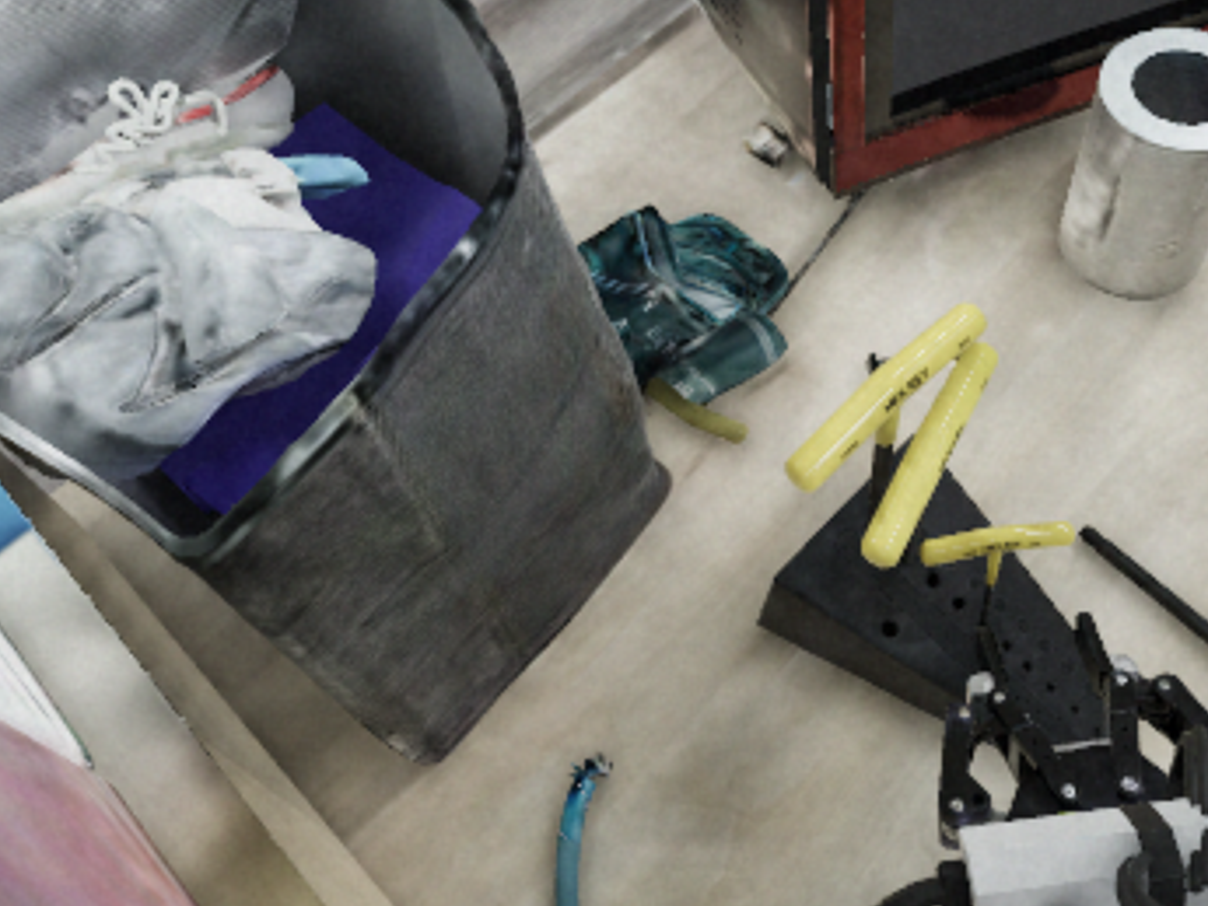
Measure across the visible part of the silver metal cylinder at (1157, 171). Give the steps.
Real span ≈ 18.1 cm
Opposite edges: (1116, 296), (1204, 32)
Apparent span = √((1204 − 1116)² + (296 − 32)²) = 278 px
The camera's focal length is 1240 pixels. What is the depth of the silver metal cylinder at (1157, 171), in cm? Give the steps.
Distance = focal length × real span ÷ apparent span = 1240 × 18.1 ÷ 278 = 80.7 cm
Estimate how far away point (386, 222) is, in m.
0.71
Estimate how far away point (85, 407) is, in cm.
50.7
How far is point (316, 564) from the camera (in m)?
0.52
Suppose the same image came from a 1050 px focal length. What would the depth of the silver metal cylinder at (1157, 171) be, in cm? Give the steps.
Distance = focal length × real span ÷ apparent span = 1050 × 18.1 ÷ 278 = 68.4 cm
